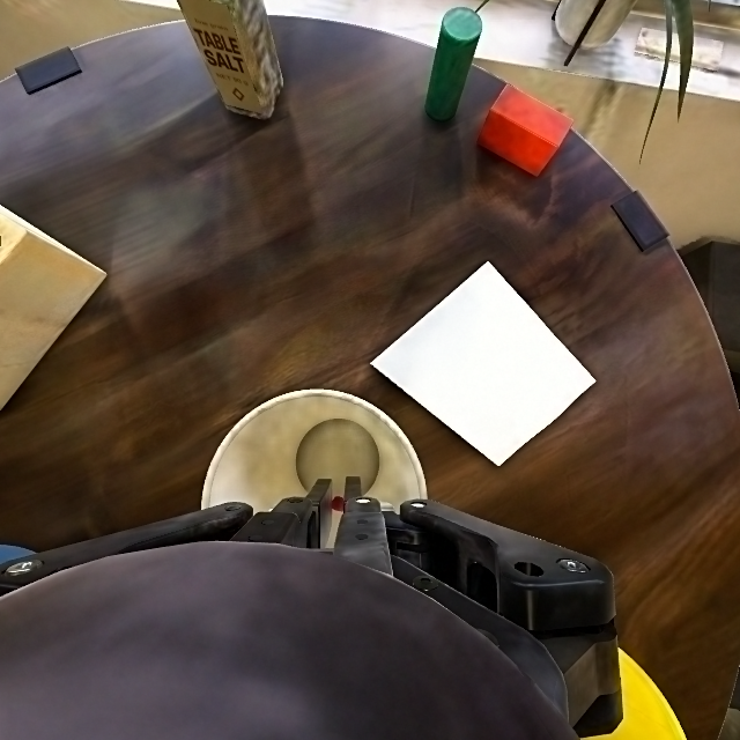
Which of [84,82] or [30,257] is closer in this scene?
[30,257]

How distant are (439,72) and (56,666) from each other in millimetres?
335

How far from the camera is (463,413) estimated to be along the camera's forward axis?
0.788 ft

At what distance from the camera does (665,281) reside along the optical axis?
0.860 ft

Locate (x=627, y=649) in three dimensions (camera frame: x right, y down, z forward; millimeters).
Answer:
(181, 196, 224)

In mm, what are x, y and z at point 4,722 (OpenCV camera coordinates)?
(-13, 13, 12)

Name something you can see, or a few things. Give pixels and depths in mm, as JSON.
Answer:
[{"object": "white paper napkin", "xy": [500, 404], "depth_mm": 241}, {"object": "red block", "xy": [517, 138], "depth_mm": 252}, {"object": "green block", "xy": [458, 56], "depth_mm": 225}]

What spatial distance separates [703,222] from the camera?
796 mm

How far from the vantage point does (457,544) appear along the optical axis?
87 mm

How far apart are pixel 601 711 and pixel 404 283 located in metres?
0.239

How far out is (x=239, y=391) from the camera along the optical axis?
0.797 ft

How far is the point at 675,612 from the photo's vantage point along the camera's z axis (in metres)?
0.228

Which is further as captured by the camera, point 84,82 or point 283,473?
point 84,82

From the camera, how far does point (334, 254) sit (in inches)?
10.21

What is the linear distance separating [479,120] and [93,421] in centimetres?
39.9

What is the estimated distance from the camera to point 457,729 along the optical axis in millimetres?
16

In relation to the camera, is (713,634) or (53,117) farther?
(53,117)

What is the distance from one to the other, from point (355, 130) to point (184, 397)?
0.264m
